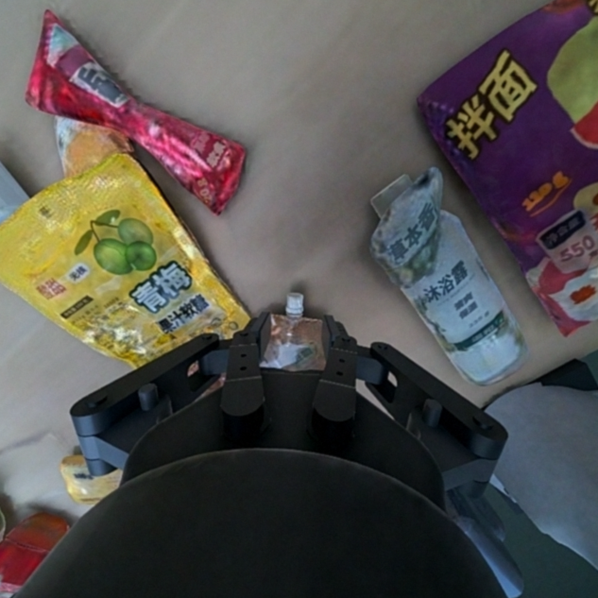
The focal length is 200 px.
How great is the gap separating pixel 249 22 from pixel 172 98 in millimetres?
89

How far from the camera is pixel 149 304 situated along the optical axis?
0.210 meters

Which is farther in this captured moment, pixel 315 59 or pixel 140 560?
pixel 315 59

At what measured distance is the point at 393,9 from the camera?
0.530ft

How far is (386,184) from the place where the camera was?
7.77 inches

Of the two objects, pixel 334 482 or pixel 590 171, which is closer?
pixel 334 482

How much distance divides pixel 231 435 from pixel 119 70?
30.0 cm

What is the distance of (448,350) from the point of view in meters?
0.214

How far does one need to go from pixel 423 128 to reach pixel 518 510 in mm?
534

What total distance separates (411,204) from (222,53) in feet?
0.671

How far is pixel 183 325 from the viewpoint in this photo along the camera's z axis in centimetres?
22.2

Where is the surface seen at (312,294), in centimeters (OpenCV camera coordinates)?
(1.5, -0.6, 23.1)

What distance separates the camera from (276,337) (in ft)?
0.708

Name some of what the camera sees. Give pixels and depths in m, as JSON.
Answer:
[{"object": "shower gel bottle", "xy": [427, 251], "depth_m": 0.171}, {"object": "red snack packet", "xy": [205, 173], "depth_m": 0.182}]

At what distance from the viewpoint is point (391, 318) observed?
0.777 ft

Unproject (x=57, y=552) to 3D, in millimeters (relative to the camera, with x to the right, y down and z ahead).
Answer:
(-29, 30, 25)

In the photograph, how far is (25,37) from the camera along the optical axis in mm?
172

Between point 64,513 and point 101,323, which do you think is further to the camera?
point 64,513
